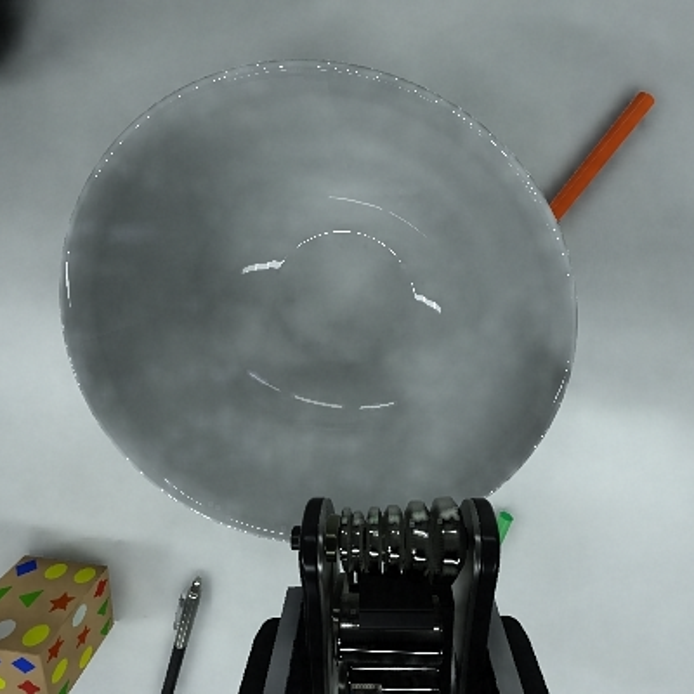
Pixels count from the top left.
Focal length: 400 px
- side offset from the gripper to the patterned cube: left 18.4 centimeters
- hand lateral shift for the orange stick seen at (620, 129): right 9.7 centimeters
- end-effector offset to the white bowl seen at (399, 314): right 0.7 centimeters, up 5.9 centimeters and forward 10.2 centimeters
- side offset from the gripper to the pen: left 14.8 centimeters
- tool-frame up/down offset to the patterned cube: down 11.0 centimeters
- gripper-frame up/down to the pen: down 20.9 centimeters
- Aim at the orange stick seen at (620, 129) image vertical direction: up
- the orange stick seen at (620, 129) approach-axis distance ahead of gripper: 9.9 centimeters
